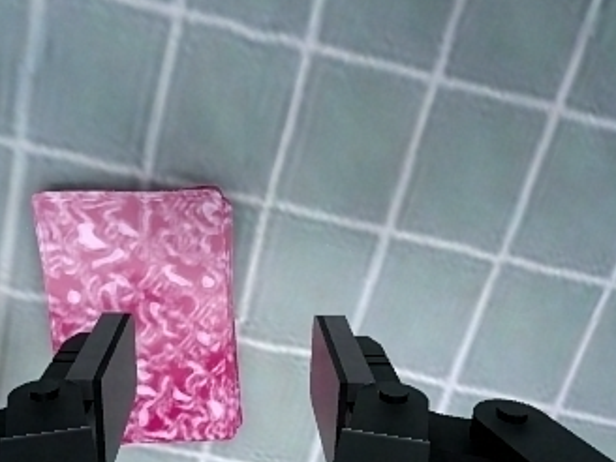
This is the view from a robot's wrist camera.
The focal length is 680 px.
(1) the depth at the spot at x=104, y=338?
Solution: 13.4 centimeters.
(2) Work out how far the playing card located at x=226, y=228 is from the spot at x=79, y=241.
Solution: 4.5 centimeters.
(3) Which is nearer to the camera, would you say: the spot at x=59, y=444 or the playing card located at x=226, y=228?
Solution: The spot at x=59, y=444.
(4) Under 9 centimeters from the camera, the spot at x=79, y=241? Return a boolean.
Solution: False
